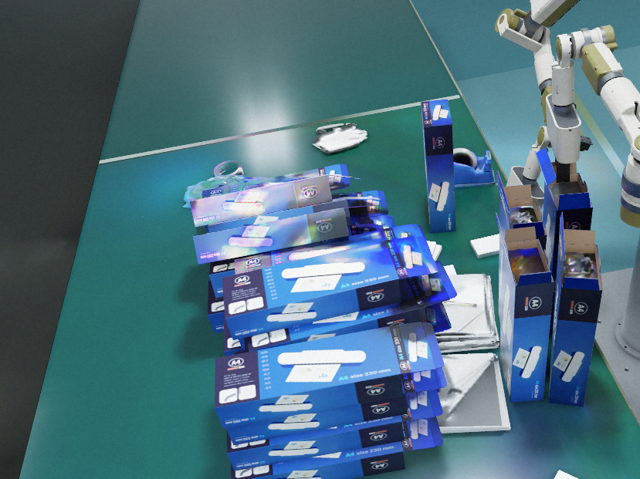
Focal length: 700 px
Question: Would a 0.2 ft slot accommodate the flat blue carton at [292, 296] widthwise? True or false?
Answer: false

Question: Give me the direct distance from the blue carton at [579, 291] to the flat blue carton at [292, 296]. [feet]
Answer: 1.8

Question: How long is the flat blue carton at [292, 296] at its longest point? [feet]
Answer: 1.5

